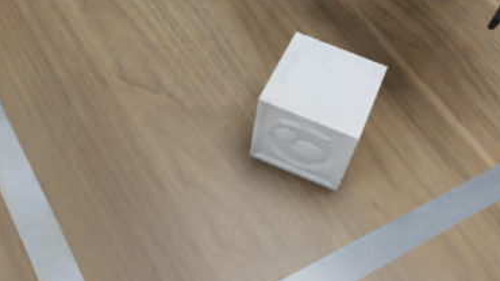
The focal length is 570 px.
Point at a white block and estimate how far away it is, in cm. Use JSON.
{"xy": [292, 115], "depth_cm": 27.8}
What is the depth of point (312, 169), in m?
0.310
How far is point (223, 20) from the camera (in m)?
0.378
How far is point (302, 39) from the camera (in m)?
0.305
